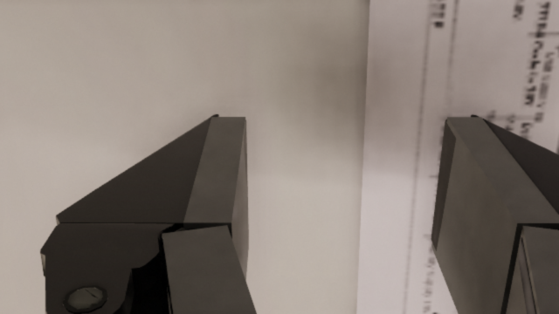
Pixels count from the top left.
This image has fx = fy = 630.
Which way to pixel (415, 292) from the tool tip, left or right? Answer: right
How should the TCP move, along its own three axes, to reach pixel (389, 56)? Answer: 1.0 cm right / 1.9 cm up / 1.8 cm forward
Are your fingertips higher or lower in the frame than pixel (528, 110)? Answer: lower
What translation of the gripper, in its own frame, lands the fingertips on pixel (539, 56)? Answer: 4.0 cm right / 1.9 cm up / 1.7 cm forward
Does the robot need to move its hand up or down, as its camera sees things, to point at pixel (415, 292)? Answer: down
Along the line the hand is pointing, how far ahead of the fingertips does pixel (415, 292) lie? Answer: approx. 1.9 cm
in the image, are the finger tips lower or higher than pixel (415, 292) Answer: higher
